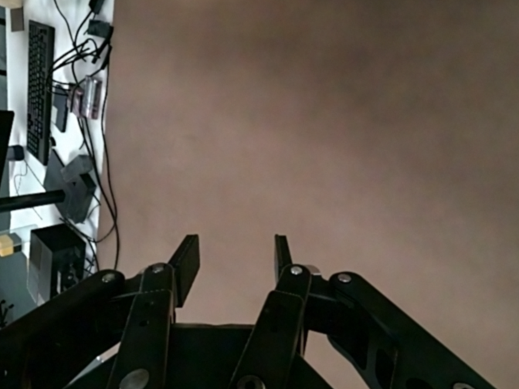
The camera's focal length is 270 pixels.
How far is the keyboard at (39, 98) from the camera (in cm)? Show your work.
Physical size: about 42.9 cm
Edge pixels: (37, 161), (42, 23)
Apparent size = sqrt((42 - 37)^2 + (161 - 23)^2) = 138 px
Depth = focal length * physical size / apparent size = 270 * 42.9 / 138 = 83.9 cm
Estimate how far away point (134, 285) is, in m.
0.111
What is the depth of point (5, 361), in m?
0.069
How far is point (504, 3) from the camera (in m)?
0.264
